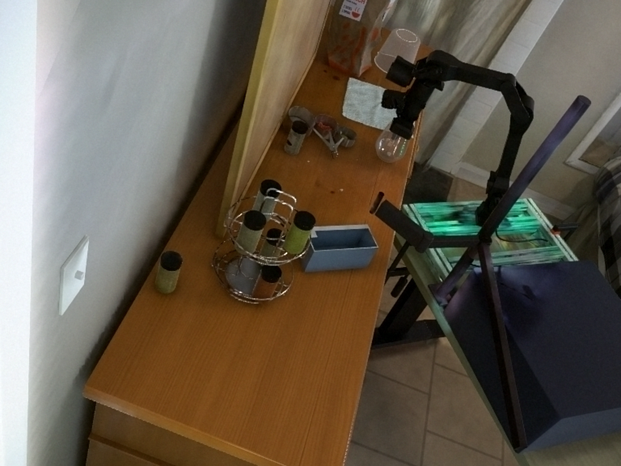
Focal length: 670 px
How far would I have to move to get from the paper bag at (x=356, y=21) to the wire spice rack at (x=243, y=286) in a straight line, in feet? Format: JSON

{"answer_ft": 3}

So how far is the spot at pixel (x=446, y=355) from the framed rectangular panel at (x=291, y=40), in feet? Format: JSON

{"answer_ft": 5}

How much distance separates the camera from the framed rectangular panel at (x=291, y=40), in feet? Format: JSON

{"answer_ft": 5}

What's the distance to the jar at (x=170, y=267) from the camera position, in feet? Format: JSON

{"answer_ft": 4}

